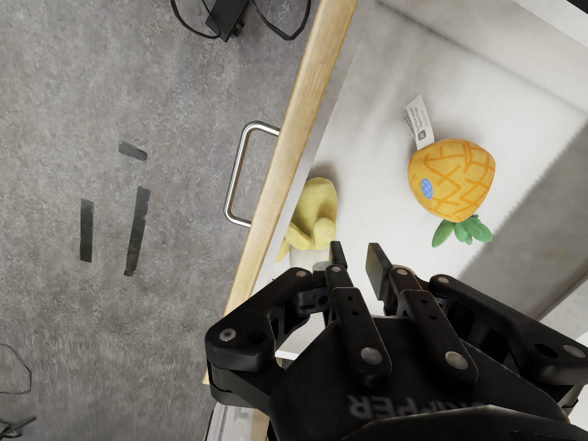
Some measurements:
Distance (the spot at pixel (351,157), the toy pineapple at pixel (458,175))	0.112 m
Distance (the spot at pixel (175,190), the spot at pixel (148,46))	0.493 m
Distance (the spot at pixel (322,5), the spot at pixel (119,10))	1.013 m
Distance (the spot at pixel (401,8), the spot at pixel (486,220))	0.273 m
